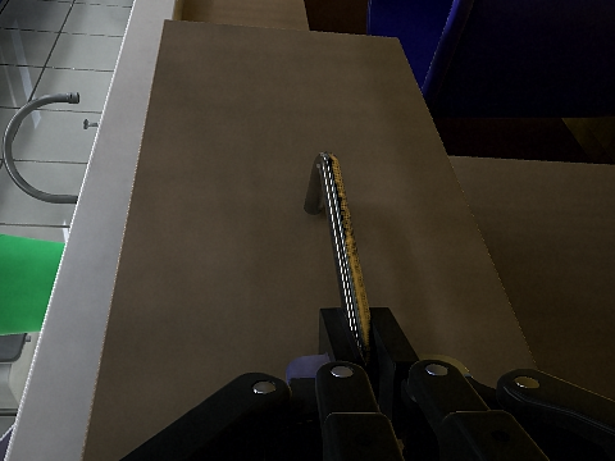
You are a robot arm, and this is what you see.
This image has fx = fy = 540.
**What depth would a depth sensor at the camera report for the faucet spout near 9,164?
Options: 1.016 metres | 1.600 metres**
1.016 metres

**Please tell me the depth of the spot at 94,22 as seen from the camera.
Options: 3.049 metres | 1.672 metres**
1.672 metres

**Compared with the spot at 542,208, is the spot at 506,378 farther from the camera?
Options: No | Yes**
No

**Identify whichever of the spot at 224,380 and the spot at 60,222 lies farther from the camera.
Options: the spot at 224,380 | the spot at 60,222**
the spot at 60,222

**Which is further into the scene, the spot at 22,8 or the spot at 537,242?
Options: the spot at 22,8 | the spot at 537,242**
the spot at 22,8

